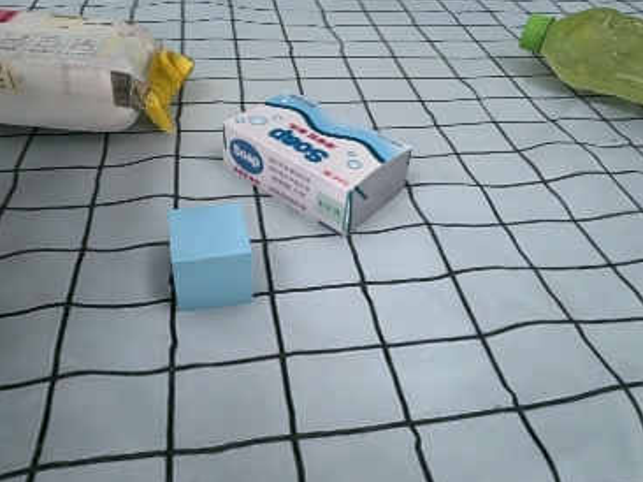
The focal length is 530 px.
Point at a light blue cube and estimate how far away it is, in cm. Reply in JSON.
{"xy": [223, 277], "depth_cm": 24.4}
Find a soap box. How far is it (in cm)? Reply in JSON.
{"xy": [271, 152], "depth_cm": 30.5}
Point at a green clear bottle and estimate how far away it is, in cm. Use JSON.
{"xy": [608, 58], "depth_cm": 41.9}
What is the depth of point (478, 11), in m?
0.59
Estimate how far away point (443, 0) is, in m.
0.61
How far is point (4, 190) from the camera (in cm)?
31.2
